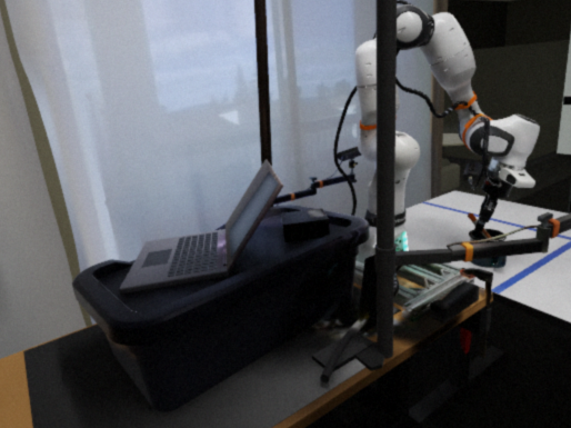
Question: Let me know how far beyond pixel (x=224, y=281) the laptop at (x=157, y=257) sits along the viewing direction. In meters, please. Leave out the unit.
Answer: 0.193

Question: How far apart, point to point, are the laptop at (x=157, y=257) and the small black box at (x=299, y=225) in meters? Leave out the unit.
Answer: 0.358

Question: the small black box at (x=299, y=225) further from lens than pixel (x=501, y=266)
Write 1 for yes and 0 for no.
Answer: 0

